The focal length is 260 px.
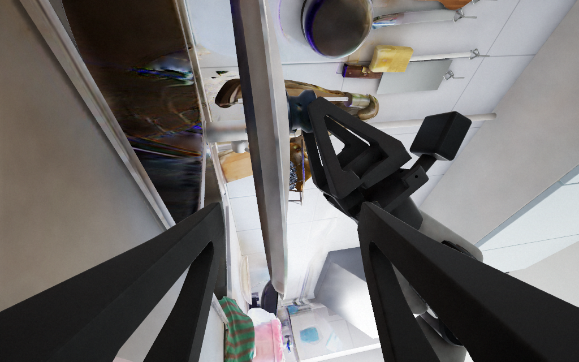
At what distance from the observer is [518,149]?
2.630ft

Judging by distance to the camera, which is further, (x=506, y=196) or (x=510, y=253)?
(x=510, y=253)

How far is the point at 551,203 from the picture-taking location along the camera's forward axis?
30.66 inches

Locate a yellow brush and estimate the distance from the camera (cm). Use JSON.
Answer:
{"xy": [387, 60], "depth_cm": 61.3}

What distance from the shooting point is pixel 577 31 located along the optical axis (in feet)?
2.078

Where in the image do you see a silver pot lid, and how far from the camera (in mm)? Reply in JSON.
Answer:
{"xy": [259, 98], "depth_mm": 84}

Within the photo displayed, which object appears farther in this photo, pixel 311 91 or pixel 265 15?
pixel 311 91

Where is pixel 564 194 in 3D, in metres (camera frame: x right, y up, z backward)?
(0.802, -0.040, -0.747)

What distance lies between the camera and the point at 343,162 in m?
0.263

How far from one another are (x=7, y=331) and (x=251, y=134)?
1.075ft

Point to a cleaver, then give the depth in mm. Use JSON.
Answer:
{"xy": [424, 80], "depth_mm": 713}

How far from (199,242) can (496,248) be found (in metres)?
1.308

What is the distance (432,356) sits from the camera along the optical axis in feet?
0.230

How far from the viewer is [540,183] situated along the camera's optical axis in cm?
75.1

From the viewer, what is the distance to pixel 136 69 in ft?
1.521

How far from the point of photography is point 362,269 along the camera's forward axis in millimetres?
1465

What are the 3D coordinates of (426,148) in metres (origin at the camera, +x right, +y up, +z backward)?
(0.130, 0.031, -0.242)

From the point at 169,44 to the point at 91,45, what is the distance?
121 mm

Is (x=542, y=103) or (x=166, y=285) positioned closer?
(x=166, y=285)

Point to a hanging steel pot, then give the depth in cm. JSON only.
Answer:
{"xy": [343, 23], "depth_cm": 51.2}

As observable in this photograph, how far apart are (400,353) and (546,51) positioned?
1.006 metres
